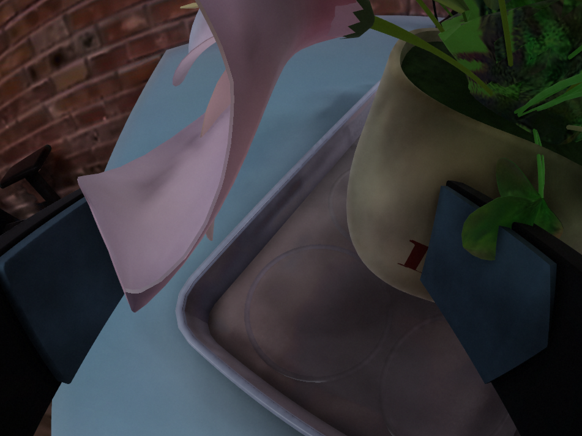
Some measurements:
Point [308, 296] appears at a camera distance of 6.8 in.
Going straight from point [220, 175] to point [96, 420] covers 8.3 in.
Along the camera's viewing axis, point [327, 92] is 12.3 in out.
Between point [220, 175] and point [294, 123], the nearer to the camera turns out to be point [220, 175].
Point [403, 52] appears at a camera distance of 3.4 in.
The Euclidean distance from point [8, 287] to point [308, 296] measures 6.2 in.
